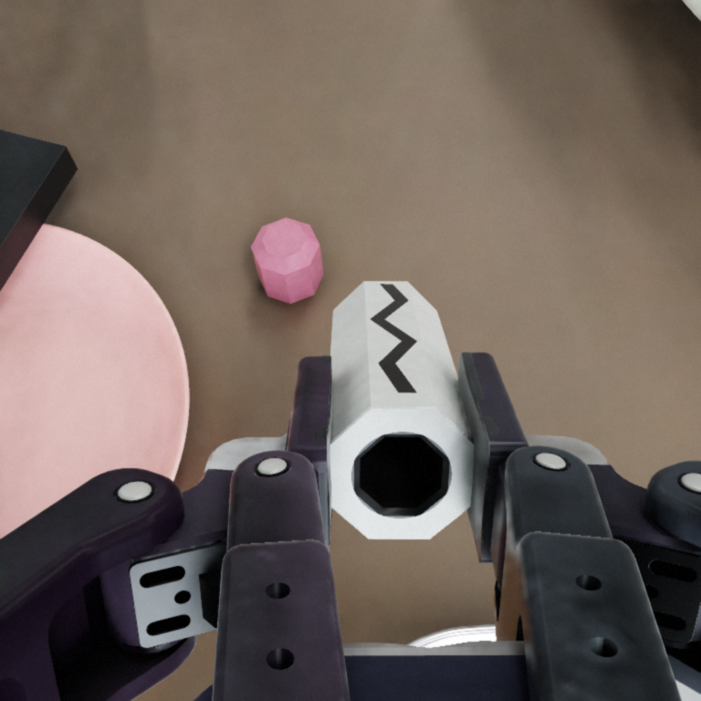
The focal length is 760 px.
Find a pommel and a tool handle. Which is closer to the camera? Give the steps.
Pommel: pixel (275, 251), depth ≈ 32.6 cm
Tool handle: pixel (385, 361), depth ≈ 14.1 cm
Depths: 14.1 < 32.6
Closer: tool handle
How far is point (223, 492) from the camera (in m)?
0.108
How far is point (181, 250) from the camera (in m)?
0.366
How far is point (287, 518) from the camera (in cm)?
9.3
